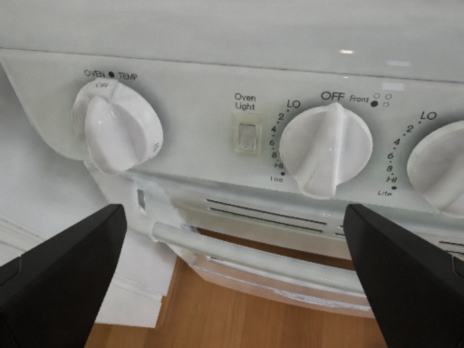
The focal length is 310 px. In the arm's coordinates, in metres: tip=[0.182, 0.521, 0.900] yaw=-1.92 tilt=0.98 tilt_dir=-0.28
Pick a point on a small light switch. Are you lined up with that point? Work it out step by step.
Small light switch: pixel (250, 130)
Where the gripper would land if lowered straight down: (261, 323)
Gap right in the image ≈ 0.006 m (as if seen from straight overhead; perspective puts the point's pixel left of the landing spot)
Gap up in the image ≈ 0.075 m
Image right, in the arm's axes = (cos(yaw), sin(yaw)) = (cos(-1.92), sin(-1.92)) = (-0.342, -0.940)
Image up, in the arm's axes = (-sin(yaw), cos(yaw)) = (0.940, -0.342)
Move = gap right × image right + gap up × image up = 0.006 × (-0.342, -0.940) + 0.075 × (0.940, -0.342) = (0.068, -0.031) m
Goal = tip + move = (0.182, 0.521) + (0.068, -0.031) = (0.250, 0.490) m
Length of the move = √(0.068² + (-0.031)²) = 0.075 m
Lined up (within 0.02 m)? 0.075 ≥ 0.02, so no
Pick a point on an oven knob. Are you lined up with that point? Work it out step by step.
Oven knob: pixel (134, 140)
Where the gripper would land if lowered straight down: (261, 323)
Gap right in the image ≈ -0.066 m
Gap up in the image ≈ 0.071 m
Image right, in the arm's axes = (cos(yaw), sin(yaw)) = (cos(-1.92), sin(-1.92)) = (-0.342, -0.940)
Image up, in the arm's axes = (-sin(yaw), cos(yaw)) = (0.940, -0.342)
Move = gap right × image right + gap up × image up = -0.066 × (-0.342, -0.940) + 0.071 × (0.940, -0.342) = (0.089, 0.038) m
Goal = tip + move = (0.182, 0.521) + (0.089, 0.038) = (0.271, 0.559) m
Length of the move = √(0.089² + 0.038²) = 0.097 m
Lined up (within 0.02 m)? 0.097 ≥ 0.02, so no
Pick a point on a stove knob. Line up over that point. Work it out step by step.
Stove knob: pixel (306, 144)
Where the gripper would land if lowered straight down: (261, 323)
Gap right in the image ≈ 0.037 m
Gap up in the image ≈ 0.057 m
Image right, in the arm's axes = (cos(yaw), sin(yaw)) = (cos(-1.92), sin(-1.92)) = (-0.342, -0.940)
Image up, in the arm's axes = (-sin(yaw), cos(yaw)) = (0.940, -0.342)
Move = gap right × image right + gap up × image up = 0.037 × (-0.342, -0.940) + 0.057 × (0.940, -0.342) = (0.041, -0.054) m
Goal = tip + move = (0.182, 0.521) + (0.041, -0.054) = (0.223, 0.467) m
Length of the move = √(0.041² + (-0.054)²) = 0.068 m
Lined up before the move (within 0.02 m)? 0.068 ≥ 0.02, so no
